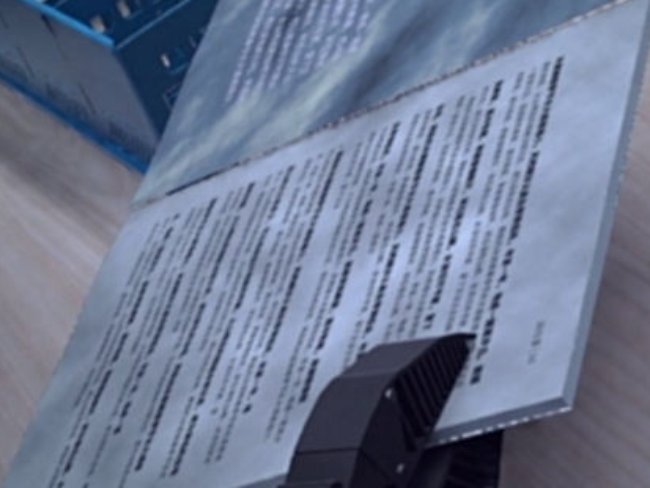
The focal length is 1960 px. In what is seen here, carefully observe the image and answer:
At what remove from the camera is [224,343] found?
69.3 centimetres

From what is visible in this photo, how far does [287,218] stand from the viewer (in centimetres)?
72.6

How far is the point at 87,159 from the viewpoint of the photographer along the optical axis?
1.090m

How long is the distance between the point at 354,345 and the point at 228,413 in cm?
5.3

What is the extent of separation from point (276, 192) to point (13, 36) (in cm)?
41.7

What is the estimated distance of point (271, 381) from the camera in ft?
2.144

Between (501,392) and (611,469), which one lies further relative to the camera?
(611,469)

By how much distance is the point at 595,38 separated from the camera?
2.206ft

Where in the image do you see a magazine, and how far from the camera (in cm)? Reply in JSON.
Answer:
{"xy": [513, 191], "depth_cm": 63.7}

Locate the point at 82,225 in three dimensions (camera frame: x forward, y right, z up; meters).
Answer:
(1.035, -0.128, 0.010)

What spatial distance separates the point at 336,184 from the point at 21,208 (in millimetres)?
395

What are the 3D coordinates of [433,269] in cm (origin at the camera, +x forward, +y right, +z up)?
(63.6, 3.5, -0.8)

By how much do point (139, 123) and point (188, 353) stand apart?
0.323 meters

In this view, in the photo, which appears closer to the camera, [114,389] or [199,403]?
[199,403]

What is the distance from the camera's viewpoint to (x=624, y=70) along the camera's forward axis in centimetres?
64.6

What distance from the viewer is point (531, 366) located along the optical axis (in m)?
0.567

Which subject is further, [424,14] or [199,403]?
[424,14]

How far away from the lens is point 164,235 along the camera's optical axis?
0.785 meters
